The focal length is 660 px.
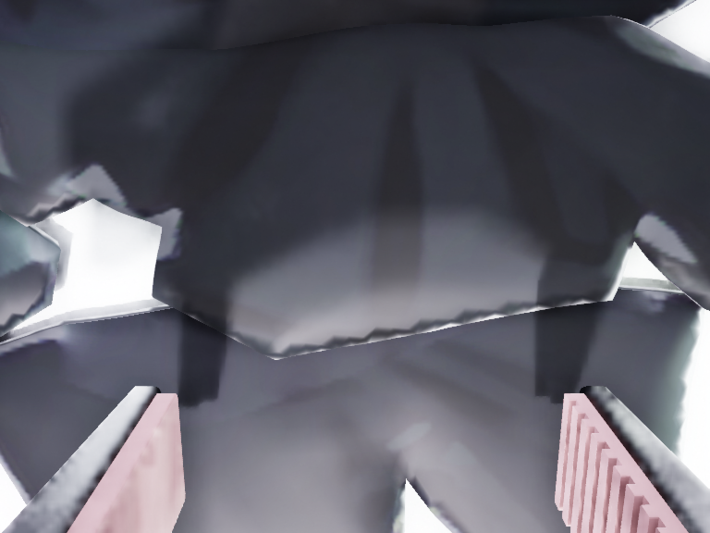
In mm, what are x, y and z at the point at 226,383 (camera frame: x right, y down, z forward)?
(-25, 22, 127)

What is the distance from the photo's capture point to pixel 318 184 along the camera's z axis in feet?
0.404

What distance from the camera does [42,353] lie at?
5.07 inches

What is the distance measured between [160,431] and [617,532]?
0.063 meters

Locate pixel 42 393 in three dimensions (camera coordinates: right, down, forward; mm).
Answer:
(-61, 25, 127)

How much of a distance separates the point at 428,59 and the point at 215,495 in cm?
9.2

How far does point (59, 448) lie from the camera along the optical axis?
0.416ft

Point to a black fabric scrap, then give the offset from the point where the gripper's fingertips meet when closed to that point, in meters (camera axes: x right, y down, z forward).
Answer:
[497, 163], offset (0.024, -0.047, 0.012)

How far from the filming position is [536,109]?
4.90 inches

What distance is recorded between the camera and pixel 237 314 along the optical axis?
126 millimetres

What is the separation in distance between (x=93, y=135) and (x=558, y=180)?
89 millimetres

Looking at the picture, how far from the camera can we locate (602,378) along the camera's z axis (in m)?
0.128

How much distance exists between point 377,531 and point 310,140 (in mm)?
76

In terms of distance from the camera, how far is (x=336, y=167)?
4.85 inches

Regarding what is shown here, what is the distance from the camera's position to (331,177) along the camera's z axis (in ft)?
0.404
